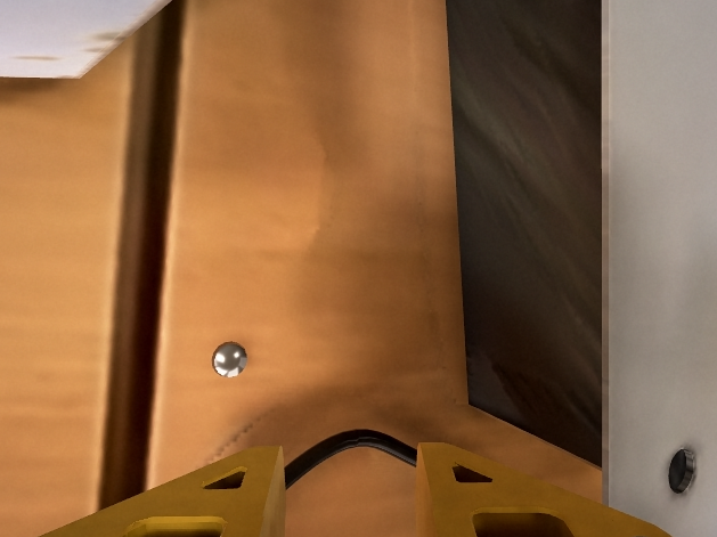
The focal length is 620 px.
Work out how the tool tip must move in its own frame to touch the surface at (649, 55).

50 mm right, 54 mm up and 35 mm forward in the gripper frame.

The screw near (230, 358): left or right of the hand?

That's left.

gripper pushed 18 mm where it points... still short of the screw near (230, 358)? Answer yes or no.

yes

